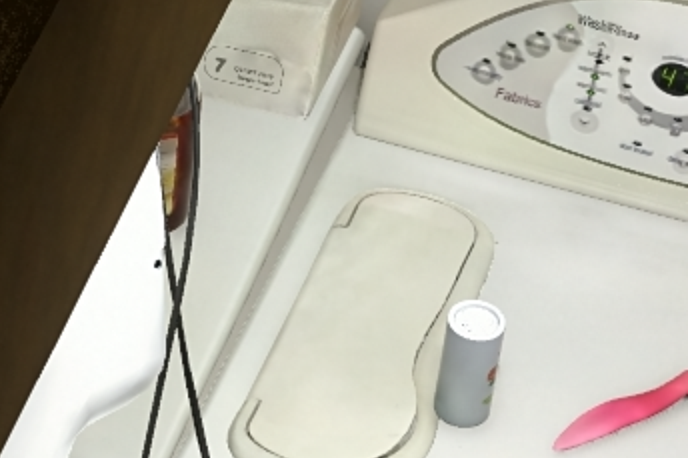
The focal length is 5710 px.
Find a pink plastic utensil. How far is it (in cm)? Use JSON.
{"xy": [577, 431], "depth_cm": 407.4}
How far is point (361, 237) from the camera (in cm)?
422.1
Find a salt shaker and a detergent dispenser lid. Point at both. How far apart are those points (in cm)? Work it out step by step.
Salt shaker: at (461, 369), depth ≈ 404.5 cm
Detergent dispenser lid: at (367, 277), depth ≈ 418.6 cm
Offset across the image ≈ 7.9 cm
Depth offset = 418.6 − 404.5 = 14.1 cm
Distance = √(offset across the image² + depth offset²) = √(7.9² + 14.1²) = 16.2 cm
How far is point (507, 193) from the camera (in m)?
4.27
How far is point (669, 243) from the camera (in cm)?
423.0
